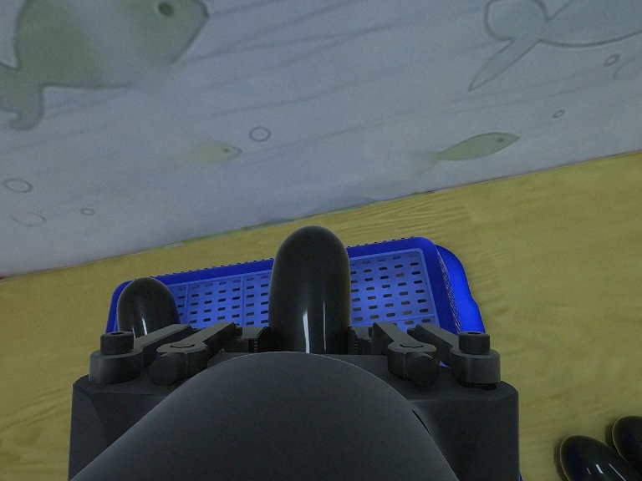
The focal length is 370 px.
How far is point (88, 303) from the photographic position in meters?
0.445

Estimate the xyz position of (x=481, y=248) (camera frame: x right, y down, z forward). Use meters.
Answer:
(0.166, 0.008, 0.389)

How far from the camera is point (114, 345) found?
7.8 cm

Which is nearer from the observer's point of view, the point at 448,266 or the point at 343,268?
the point at 343,268

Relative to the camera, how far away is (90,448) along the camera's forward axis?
67mm

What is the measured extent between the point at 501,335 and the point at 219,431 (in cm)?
37.3

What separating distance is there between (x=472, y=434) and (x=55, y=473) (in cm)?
45.9

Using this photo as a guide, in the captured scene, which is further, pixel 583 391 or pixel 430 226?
pixel 430 226

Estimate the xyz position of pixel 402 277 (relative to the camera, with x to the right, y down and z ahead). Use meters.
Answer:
(0.062, 0.028, 0.282)

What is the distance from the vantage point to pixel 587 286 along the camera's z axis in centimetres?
35.4

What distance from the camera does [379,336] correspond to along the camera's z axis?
10.8 cm

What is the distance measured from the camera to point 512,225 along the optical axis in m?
0.394

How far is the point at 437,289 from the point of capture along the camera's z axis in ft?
0.900

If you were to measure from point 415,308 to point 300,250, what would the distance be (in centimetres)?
12.6

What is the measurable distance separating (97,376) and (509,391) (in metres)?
0.084

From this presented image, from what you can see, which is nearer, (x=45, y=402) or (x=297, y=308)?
(x=297, y=308)

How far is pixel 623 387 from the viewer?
314 millimetres
